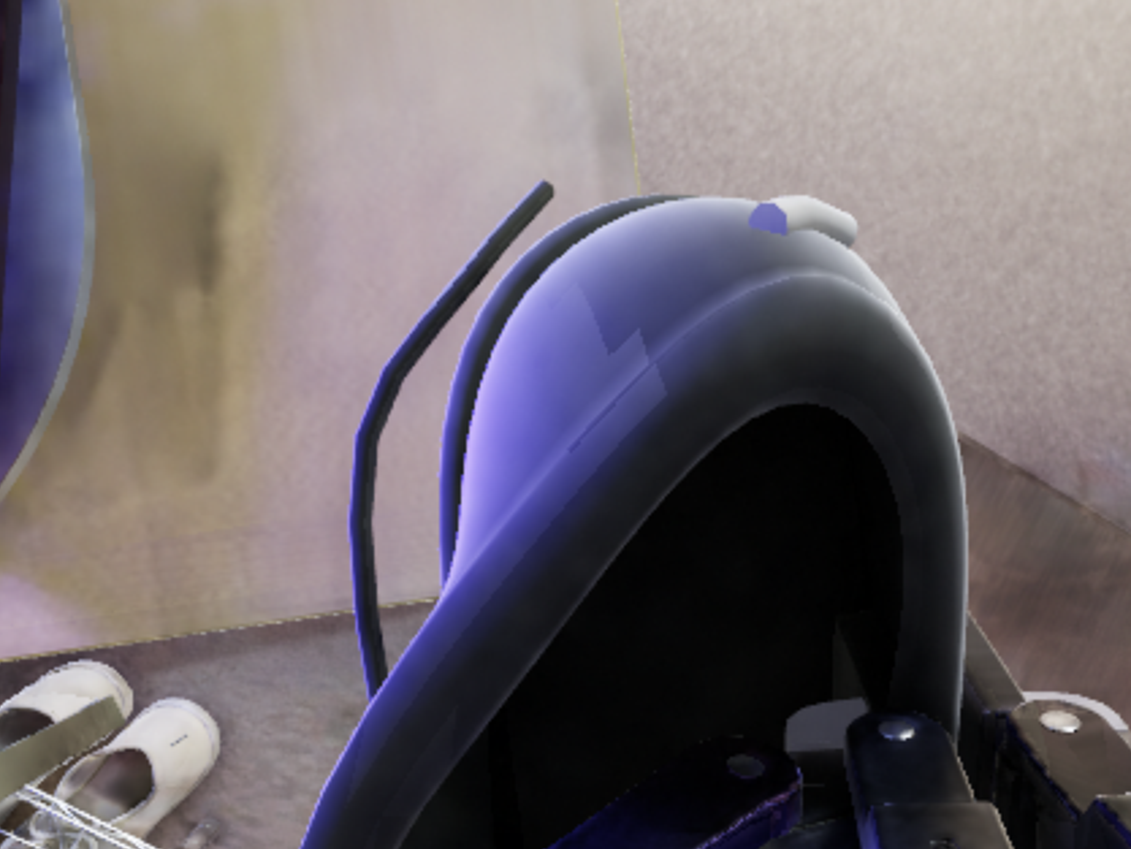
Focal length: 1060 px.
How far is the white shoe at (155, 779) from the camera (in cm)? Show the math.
Physical size ≈ 9.2 cm
Edges: (116, 740), (178, 802)
Size in pixels = √((178 - 116)² + (802 - 740)²) = 88 px
Depth = focal length × physical size / size in pixels = 1060 × 9.2 / 88 = 110.8 cm
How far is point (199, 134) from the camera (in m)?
0.247
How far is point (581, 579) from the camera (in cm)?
9.7
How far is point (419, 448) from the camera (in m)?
0.259
